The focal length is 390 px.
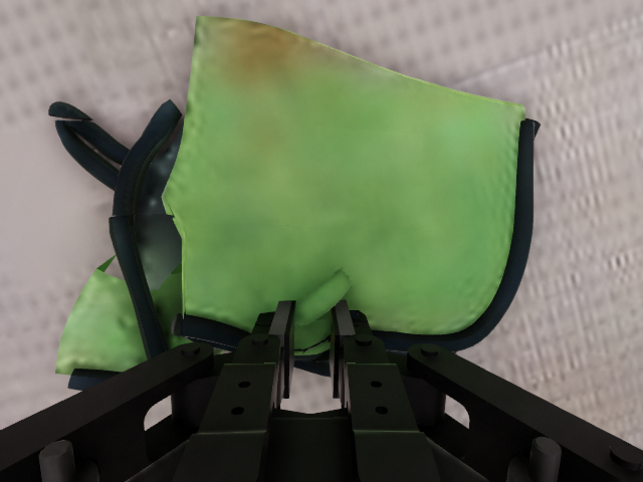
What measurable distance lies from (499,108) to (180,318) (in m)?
0.16

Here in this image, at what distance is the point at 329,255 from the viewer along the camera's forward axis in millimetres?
149

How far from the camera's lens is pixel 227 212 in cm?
14.6

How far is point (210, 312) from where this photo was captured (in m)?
0.15

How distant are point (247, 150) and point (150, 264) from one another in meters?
0.06

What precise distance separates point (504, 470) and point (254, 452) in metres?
0.06

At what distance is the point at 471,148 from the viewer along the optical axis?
0.498ft

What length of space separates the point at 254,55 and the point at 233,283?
8.5 centimetres

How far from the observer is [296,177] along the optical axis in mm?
143

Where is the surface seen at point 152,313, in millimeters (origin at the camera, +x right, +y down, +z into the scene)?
(-68, 29, 157)

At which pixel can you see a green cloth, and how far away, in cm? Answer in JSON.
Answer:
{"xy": [280, 183], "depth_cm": 14.3}

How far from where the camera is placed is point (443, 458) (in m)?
0.07

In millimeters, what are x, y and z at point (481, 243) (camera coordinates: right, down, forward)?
(64, 1, 154)

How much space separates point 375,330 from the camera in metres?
0.16

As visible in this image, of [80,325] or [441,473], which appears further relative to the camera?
[80,325]

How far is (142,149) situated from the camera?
15.7 cm

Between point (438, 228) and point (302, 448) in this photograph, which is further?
point (438, 228)
